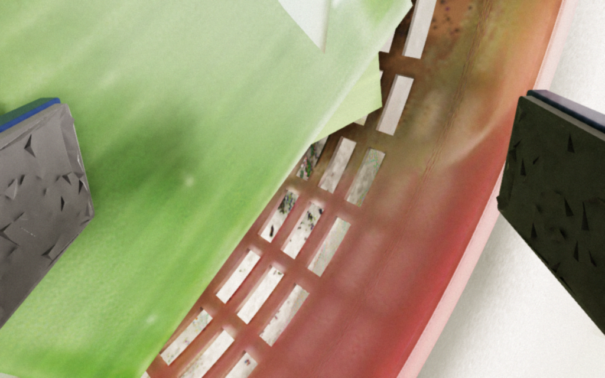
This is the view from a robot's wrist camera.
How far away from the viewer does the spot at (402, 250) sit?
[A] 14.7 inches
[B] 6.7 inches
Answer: [B]
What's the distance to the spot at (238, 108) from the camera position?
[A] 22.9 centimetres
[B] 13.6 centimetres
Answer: [B]
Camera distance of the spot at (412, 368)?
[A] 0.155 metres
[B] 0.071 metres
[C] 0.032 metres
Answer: [A]
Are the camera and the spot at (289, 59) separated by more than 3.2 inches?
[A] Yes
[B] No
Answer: [A]
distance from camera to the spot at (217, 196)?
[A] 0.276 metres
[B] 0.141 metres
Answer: [B]
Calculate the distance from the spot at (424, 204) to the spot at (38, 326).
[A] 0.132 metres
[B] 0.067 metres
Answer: [A]
